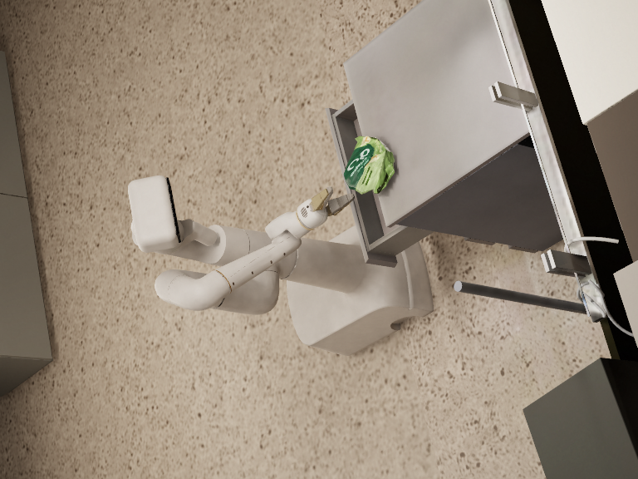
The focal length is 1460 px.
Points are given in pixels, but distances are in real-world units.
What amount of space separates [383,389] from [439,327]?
359mm

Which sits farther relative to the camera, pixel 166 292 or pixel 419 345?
pixel 419 345

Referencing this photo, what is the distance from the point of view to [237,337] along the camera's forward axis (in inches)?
243.81

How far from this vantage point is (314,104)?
600.8 centimetres

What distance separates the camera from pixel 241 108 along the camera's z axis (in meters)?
6.362

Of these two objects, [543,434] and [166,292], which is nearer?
[543,434]

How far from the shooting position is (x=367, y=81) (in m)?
4.630

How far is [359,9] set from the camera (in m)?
5.876

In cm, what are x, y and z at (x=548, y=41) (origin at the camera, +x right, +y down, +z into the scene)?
(68.1, -58.7, 431.8)

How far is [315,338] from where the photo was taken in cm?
546.6

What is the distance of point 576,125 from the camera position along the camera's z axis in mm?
4203

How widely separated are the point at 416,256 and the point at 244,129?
126.5 cm

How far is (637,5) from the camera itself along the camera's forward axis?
349.3cm

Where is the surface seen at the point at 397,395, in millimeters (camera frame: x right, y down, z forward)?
(294, 584, 5458)

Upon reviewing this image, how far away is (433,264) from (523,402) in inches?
26.47

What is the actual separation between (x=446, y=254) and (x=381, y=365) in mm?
512

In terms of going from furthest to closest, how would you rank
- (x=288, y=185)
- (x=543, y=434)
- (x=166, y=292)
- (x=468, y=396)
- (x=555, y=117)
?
(x=288, y=185) > (x=468, y=396) > (x=166, y=292) > (x=555, y=117) > (x=543, y=434)
